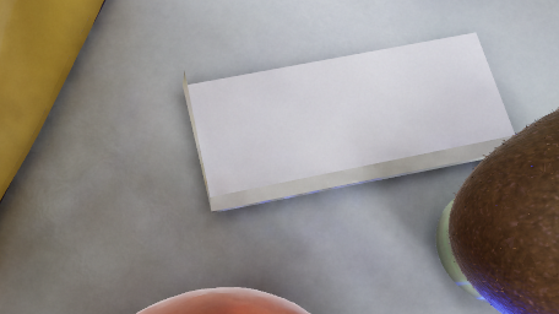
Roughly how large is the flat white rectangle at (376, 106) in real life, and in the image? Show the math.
Physical size ≈ 12.2 cm
Edges: (196, 142), (495, 83)
Size in pixels = √((495 - 196)² + (142 - 83)²) = 305 px
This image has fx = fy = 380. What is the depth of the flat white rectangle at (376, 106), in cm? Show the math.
Distance from the camera = focal length × physical size / size in pixels = 380 × 12.2 / 305 = 15.2 cm
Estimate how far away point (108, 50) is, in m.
0.161
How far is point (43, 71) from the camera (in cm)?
14.1
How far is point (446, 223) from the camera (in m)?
0.137
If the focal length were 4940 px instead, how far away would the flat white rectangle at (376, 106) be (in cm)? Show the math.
Distance from the camera = focal length × physical size / size in pixels = 4940 × 12.2 / 305 = 197.6 cm
